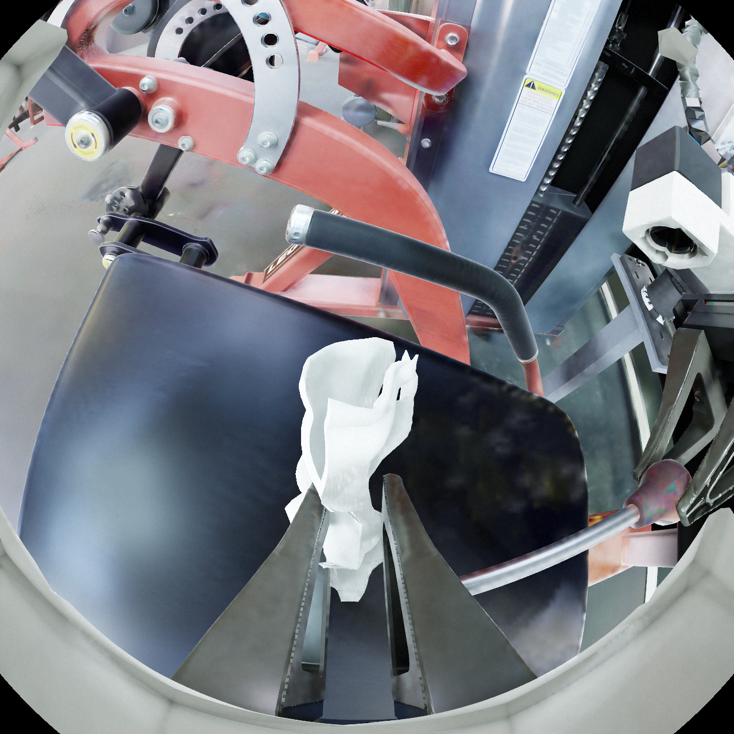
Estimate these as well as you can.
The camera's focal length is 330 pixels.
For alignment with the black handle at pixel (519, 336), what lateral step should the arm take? Right by 193 mm
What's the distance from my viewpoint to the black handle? Around 374 mm
